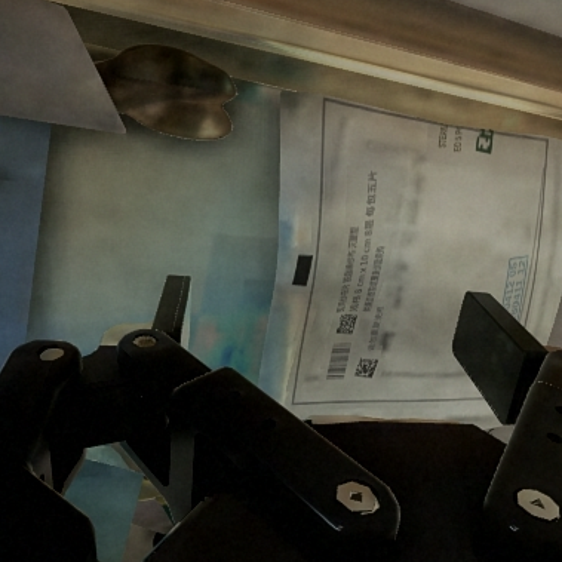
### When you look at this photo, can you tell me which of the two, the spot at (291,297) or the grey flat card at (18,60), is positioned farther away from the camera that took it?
The spot at (291,297) lies farther out.

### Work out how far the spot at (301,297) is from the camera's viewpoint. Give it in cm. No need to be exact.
I'd say 17 cm.

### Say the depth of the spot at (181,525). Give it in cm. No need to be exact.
Approximately 7 cm.

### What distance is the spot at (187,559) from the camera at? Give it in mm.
Roughly 69 mm.

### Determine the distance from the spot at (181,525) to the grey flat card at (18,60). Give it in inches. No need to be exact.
Straight line: 5 in.

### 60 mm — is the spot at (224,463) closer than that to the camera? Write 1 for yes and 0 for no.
0

